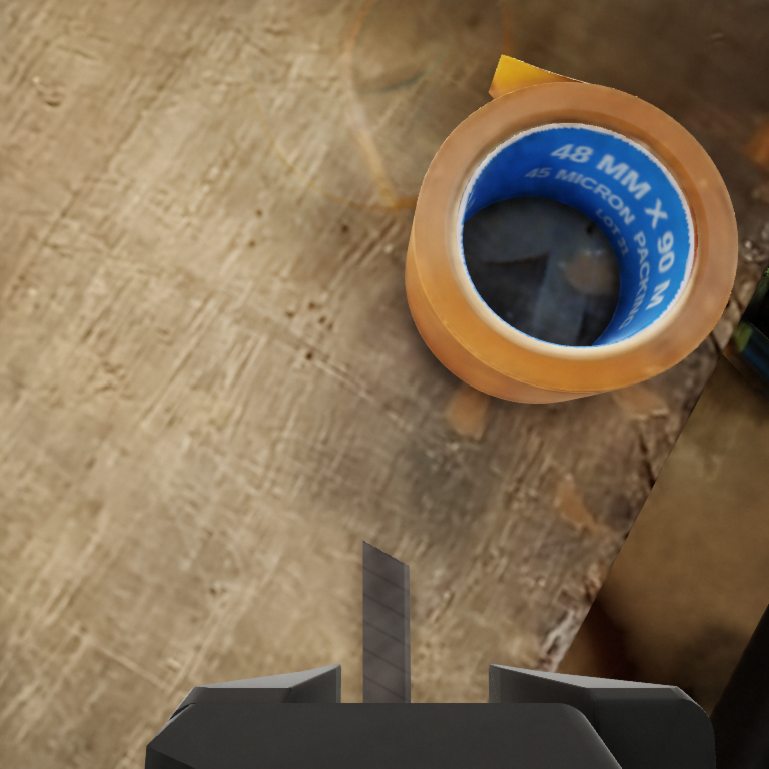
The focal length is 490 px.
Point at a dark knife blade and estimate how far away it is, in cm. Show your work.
Pixel: (395, 578)
Opposite edges: (362, 621), (409, 621)
Span in pixels = 409 - 362 = 47 px
Physical span: about 1.8 cm
Depth = focal length * physical span / span in pixels = 490 * 1.8 / 47 = 18.8 cm
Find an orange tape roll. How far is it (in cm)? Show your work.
Pixel: (654, 186)
Opposite edges: (417, 200), (729, 296)
Span in pixels = sqrt((729 - 417)^2 + (296 - 200)^2) = 326 px
Physical span: about 10.6 cm
Depth = focal length * physical span / span in pixels = 490 * 10.6 / 326 = 15.9 cm
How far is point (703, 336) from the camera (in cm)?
15.8
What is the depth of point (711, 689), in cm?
44.6
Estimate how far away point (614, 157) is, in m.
0.172
